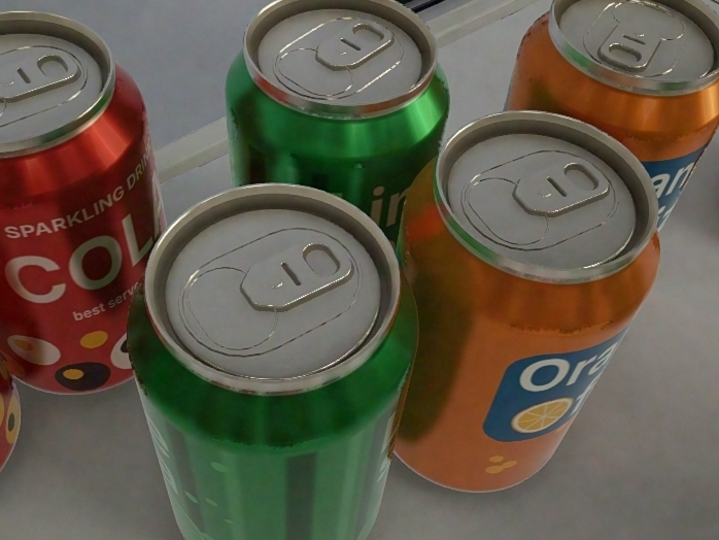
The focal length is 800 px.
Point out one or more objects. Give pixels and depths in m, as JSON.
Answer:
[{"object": "green can", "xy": [299, 361], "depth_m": 0.160}]

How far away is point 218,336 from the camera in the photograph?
0.533 feet

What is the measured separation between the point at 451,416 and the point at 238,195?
0.088 metres

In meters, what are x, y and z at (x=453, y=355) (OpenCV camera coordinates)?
(0.024, 0.021, 0.200)

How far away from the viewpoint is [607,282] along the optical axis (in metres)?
0.181

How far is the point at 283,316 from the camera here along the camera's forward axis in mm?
167

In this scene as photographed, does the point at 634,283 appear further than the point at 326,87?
No

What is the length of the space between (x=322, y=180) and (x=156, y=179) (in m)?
0.054

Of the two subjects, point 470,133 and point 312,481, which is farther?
point 470,133

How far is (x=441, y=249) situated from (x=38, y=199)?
0.325 ft

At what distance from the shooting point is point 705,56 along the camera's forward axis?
235 millimetres

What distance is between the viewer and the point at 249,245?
17.8cm

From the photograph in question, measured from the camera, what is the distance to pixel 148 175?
225mm

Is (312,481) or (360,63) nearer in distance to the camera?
(312,481)

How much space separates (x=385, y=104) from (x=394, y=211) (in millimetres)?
38

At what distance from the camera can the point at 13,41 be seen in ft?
0.709

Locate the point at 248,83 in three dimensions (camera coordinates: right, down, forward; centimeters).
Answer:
(-3.0, -5.0, 21.6)

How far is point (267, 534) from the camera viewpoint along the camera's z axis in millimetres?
196
